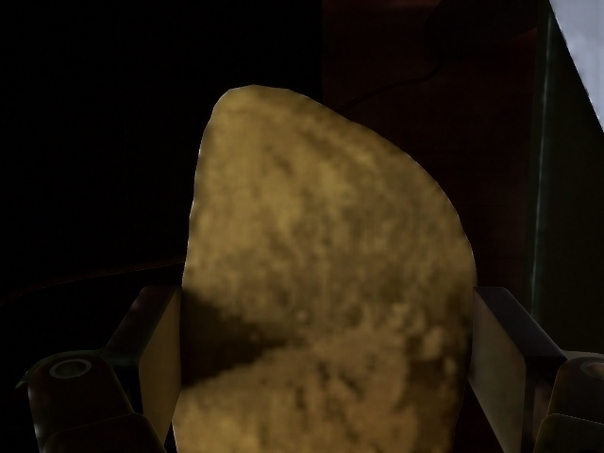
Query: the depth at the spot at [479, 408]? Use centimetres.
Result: 106.5 centimetres
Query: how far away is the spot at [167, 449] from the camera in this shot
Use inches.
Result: 24.7 inches
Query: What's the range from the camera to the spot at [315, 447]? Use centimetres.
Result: 13.6 centimetres
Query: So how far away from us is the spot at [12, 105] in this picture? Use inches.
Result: 22.7 inches
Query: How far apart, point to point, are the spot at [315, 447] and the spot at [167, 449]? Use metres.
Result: 0.537 metres
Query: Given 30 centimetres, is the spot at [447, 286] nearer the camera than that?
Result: yes
